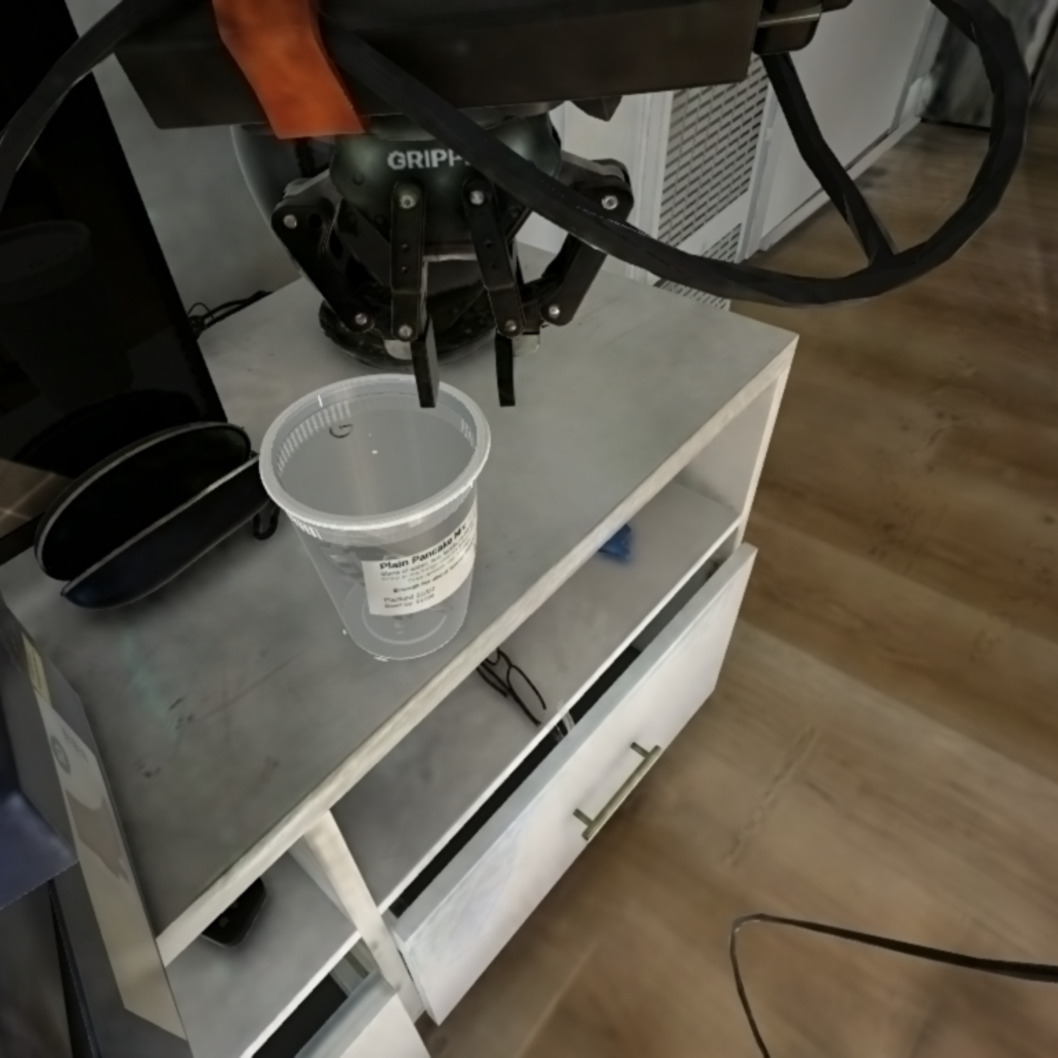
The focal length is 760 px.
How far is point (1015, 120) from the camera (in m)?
0.16
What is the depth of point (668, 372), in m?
0.63
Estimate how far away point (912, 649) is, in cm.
111.7
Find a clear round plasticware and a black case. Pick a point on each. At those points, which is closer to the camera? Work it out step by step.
Clear round plasticware: pixel (408, 448), depth ≈ 38.8 cm
Black case: pixel (91, 537), depth ≈ 52.2 cm
Comparison: 38.8 < 52.2
Closer to the camera: clear round plasticware
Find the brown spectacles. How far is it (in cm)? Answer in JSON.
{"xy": [535, 708], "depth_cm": 63.8}
